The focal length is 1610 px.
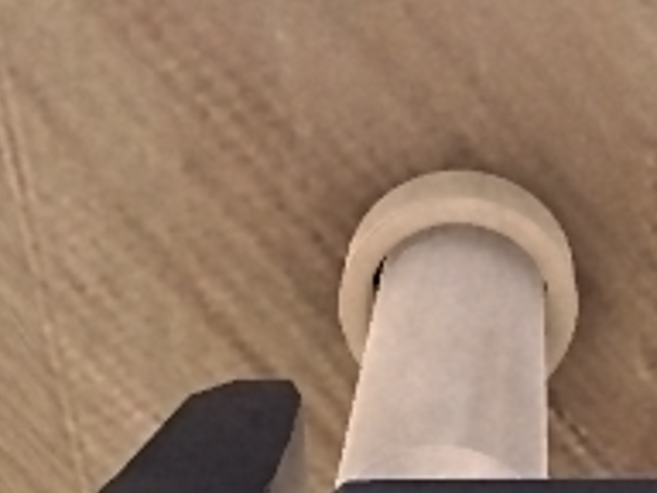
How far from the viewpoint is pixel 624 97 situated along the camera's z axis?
0.280 meters

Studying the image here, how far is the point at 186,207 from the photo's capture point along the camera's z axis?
11.61 inches

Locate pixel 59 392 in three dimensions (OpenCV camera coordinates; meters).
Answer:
(-0.050, 0.028, 0.311)

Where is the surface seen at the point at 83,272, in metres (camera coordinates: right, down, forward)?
(-0.044, 0.005, 0.301)

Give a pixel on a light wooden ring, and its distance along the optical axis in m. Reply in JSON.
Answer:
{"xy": [415, 207], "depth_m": 0.274}

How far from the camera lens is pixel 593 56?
27.8 centimetres

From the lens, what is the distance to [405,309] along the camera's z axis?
251 millimetres

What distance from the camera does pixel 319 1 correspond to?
0.916ft

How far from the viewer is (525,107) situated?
28.2 cm

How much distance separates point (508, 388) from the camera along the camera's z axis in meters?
0.226

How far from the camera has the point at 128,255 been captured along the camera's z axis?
11.78 inches

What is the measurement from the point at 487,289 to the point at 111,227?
0.077 meters
